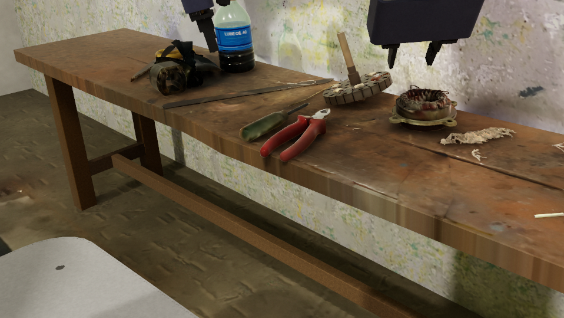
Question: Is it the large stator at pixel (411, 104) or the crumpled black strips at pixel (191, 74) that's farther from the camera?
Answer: the crumpled black strips

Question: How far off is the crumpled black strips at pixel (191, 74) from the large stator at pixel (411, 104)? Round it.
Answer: 51 centimetres

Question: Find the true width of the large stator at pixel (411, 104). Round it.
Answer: 10 centimetres

